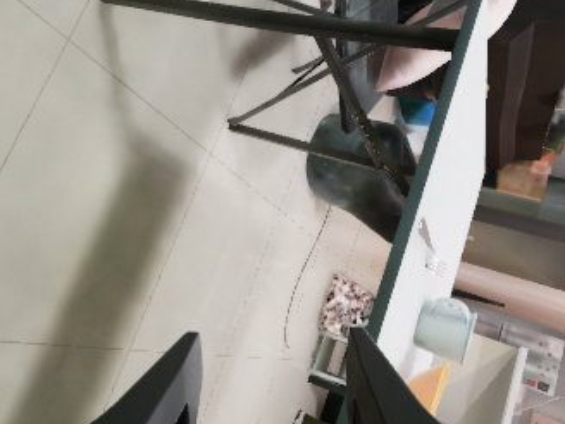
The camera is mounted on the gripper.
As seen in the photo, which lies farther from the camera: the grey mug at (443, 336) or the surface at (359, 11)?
The surface at (359, 11)
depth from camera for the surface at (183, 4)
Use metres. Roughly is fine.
Roughly 0.91 m
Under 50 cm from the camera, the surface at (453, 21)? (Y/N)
N
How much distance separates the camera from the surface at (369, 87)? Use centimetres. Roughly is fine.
Roughly 143 cm
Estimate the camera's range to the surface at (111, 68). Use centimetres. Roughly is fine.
Roughly 109 cm
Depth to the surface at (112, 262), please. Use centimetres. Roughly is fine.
Roughly 127 cm
